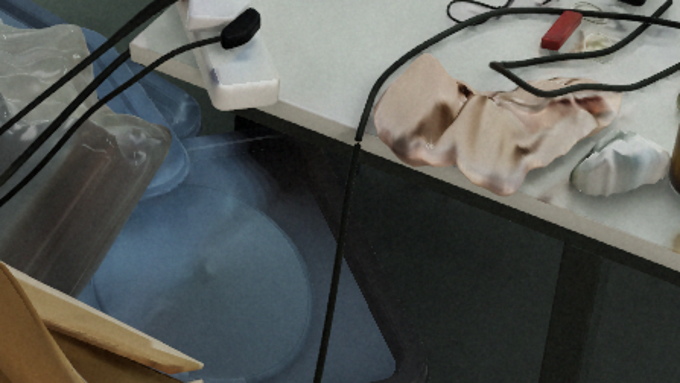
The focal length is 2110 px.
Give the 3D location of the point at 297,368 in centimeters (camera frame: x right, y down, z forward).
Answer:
(-4.9, 20.5, 245.4)

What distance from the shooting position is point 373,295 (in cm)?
254.1

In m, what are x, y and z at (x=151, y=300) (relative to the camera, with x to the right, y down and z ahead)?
(-0.224, 0.129, 2.517)

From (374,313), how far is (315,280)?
90 mm

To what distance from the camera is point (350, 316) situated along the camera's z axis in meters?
2.525

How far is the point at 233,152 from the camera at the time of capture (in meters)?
2.740

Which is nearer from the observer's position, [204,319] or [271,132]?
[204,319]

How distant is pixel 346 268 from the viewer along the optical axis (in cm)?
258.9

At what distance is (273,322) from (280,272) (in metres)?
0.088

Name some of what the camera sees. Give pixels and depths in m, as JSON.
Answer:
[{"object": "beige cloth", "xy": [448, 129], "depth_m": 1.956}, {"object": "white power strip", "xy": [256, 78], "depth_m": 1.980}]

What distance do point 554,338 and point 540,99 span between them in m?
0.234

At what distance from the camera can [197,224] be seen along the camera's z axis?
2.625m

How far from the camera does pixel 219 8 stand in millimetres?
2034

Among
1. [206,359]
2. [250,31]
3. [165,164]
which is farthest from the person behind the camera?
[165,164]

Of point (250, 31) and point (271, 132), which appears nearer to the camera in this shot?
point (250, 31)

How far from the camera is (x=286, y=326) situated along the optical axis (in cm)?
249.8

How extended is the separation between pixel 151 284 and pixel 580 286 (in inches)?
27.83

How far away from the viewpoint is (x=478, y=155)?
1929 millimetres
